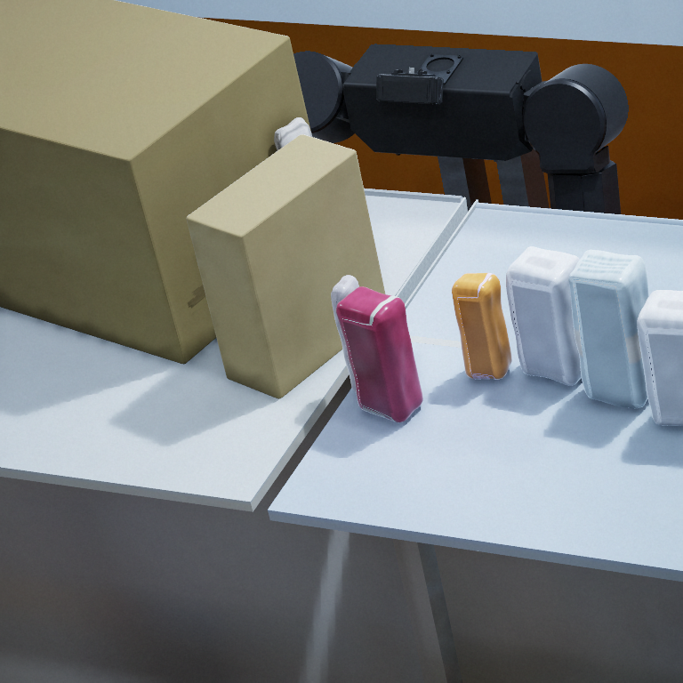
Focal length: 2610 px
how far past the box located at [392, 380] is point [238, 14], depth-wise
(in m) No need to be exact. 2.0
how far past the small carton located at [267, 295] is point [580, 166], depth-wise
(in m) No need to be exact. 0.6
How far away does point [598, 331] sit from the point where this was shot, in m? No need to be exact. 2.9
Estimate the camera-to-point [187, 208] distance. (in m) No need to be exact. 3.1
